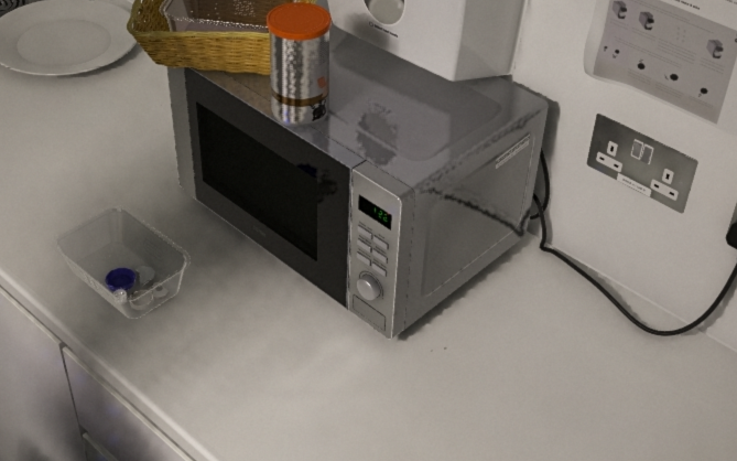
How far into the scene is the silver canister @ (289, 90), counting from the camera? 1.2 m
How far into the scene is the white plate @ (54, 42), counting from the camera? 1.8 m
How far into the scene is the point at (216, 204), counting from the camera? 1.4 m
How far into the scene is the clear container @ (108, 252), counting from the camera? 1.4 m
